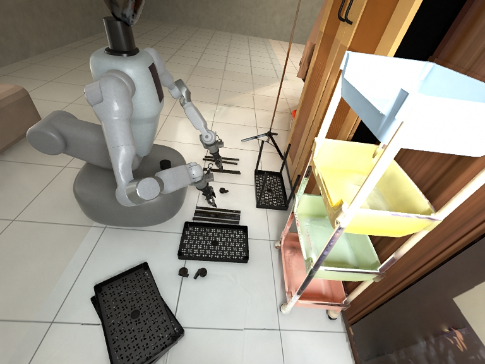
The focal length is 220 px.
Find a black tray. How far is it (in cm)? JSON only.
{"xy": [228, 226], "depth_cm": 129.8}
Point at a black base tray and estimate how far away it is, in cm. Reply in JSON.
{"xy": [269, 206], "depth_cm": 145.6}
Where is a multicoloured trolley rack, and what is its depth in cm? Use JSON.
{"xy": [352, 205], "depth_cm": 51.4}
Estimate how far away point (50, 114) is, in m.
1.066
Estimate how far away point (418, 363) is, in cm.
59.7
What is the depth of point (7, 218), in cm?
116.4
